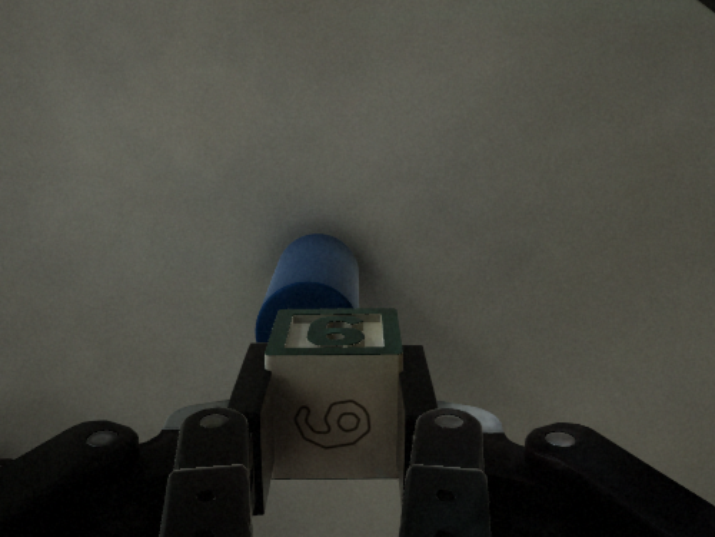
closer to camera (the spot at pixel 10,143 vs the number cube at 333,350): number cube at 333,350
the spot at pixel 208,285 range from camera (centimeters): 27
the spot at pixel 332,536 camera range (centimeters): 29
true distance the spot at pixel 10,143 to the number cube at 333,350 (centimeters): 15
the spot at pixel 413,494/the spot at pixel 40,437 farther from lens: spot at pixel 40,437
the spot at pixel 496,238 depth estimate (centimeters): 26
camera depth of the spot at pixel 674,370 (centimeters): 28
